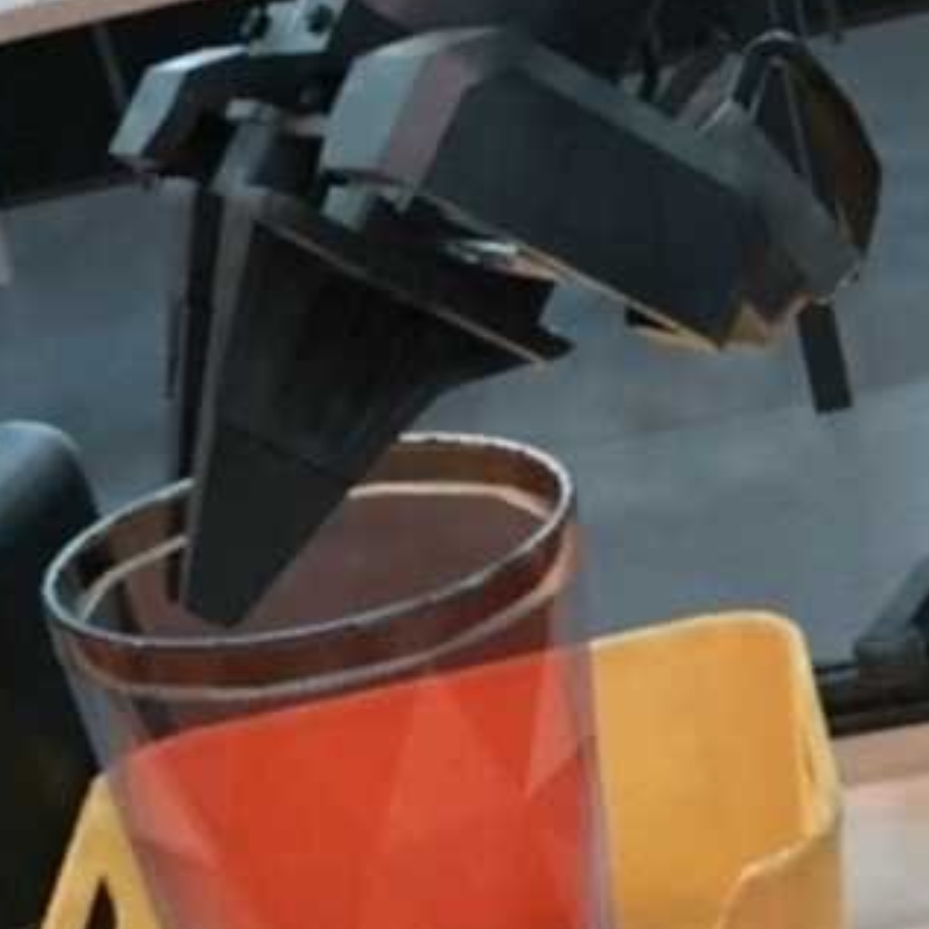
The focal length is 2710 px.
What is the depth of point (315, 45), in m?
0.450
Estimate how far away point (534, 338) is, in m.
0.450
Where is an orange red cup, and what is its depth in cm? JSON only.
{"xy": [323, 807], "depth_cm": 41.3}
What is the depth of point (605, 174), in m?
0.393
